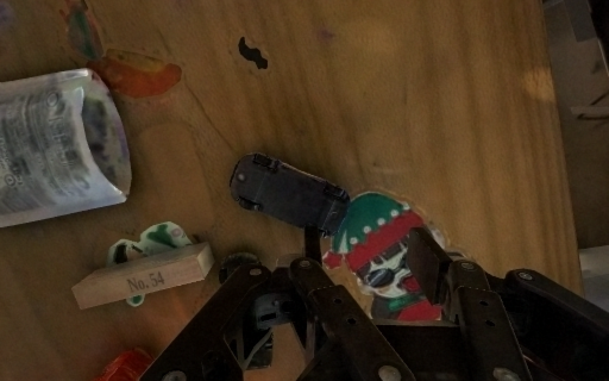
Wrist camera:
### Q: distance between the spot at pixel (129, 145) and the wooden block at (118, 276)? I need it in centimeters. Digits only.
8

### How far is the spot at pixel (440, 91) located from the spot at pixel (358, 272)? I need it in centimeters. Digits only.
12

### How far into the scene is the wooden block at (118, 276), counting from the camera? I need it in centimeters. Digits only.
18

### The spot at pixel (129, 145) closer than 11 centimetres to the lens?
No.

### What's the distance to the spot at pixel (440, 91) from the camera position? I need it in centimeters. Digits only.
19

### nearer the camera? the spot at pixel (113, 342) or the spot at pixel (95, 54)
spot at pixel (95, 54)

